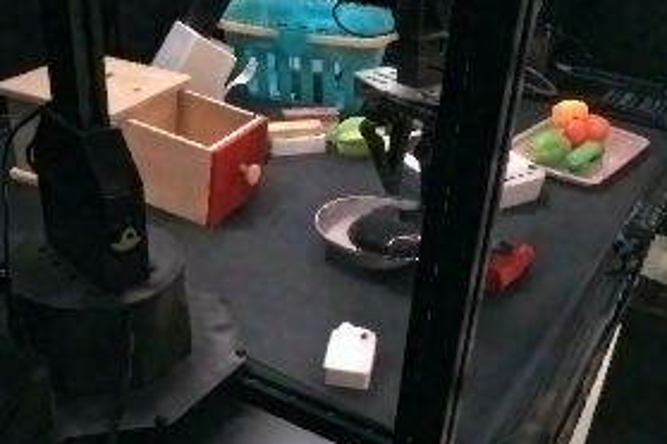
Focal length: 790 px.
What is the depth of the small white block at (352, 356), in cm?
63.5
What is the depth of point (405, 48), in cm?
71.1
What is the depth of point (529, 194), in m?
0.950
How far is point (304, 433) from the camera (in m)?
0.588
